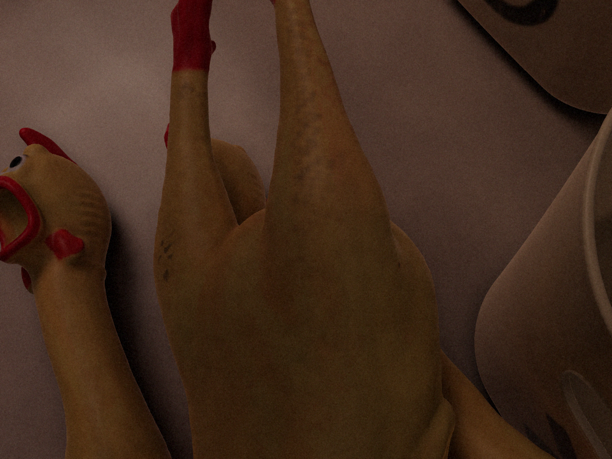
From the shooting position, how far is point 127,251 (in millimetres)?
283

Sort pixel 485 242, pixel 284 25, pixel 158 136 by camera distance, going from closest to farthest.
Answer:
pixel 284 25 < pixel 485 242 < pixel 158 136

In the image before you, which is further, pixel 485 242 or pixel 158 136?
pixel 158 136

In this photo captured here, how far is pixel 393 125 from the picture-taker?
0.302 m

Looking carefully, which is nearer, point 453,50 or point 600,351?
point 600,351

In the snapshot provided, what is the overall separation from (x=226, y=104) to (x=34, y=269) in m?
0.123

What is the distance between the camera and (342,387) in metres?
0.148

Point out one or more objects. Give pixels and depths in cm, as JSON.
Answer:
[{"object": "yellow rubber chicken", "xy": [353, 280], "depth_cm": 14.9}]

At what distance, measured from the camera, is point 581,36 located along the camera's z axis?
0.831ft

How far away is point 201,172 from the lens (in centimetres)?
19.8

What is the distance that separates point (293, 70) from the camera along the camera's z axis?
17.1cm

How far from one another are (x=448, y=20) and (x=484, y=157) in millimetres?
80

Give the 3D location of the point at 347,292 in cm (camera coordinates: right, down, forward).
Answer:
(1.0, 1.5, 14.9)

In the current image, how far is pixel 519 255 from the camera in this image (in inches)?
7.91

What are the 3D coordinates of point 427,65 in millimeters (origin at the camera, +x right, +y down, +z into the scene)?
(62, -83, 313)

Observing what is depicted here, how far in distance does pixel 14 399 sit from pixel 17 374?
0.41 inches

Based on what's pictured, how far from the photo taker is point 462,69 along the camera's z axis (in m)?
0.312

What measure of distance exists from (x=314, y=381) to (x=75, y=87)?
22.9 cm
